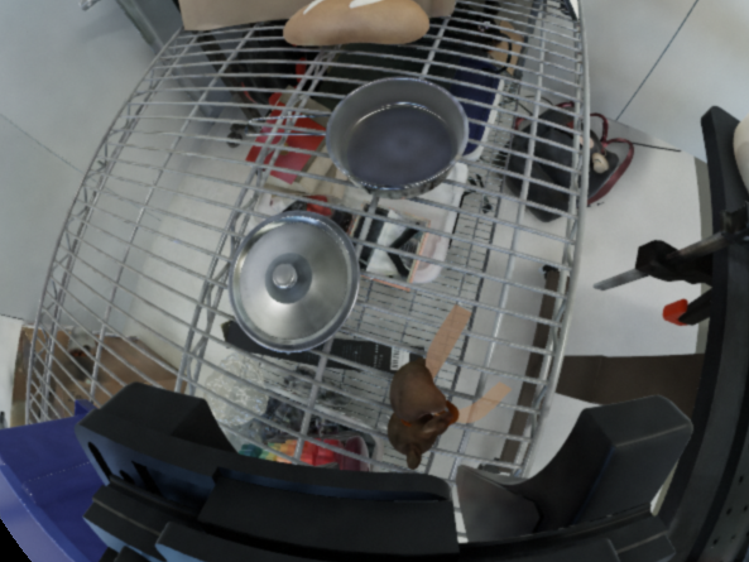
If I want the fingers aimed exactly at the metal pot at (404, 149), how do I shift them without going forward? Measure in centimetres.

Right by 0.3 centimetres, up by 15.0 centimetres.

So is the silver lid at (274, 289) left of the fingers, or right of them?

Left.

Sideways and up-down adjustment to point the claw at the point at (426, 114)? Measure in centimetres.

Right by 2.0 centimetres, up by 18.0 centimetres.

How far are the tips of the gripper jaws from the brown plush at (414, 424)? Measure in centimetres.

Approximately 3.9 centimetres.

